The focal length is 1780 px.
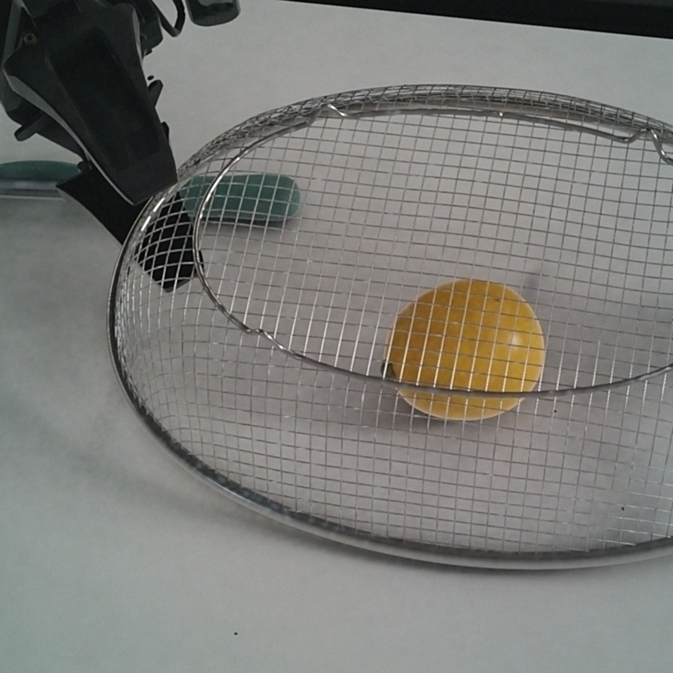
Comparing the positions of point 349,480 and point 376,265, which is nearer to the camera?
point 349,480

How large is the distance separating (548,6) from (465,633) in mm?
516

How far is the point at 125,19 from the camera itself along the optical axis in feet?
2.245

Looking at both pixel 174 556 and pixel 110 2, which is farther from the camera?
pixel 110 2

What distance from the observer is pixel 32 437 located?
0.744 metres

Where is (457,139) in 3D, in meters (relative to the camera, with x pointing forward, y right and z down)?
(0.903, 0.061, -0.100)

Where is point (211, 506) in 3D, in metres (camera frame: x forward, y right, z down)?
(0.714, -0.050, 0.068)

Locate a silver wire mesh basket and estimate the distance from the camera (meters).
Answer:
(179, 451), 0.713 meters

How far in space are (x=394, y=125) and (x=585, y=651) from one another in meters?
0.345

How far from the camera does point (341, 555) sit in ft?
2.275

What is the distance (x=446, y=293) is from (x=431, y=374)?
0.115ft

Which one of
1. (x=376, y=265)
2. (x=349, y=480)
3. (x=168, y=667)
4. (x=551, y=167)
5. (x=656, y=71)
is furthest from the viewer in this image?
(x=656, y=71)

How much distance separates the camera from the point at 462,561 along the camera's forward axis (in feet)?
2.230

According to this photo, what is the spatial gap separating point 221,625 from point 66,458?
11.2 cm

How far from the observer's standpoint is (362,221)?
0.852m

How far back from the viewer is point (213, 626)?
667 millimetres

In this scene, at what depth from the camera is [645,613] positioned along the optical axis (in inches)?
26.39

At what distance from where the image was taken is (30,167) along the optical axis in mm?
869
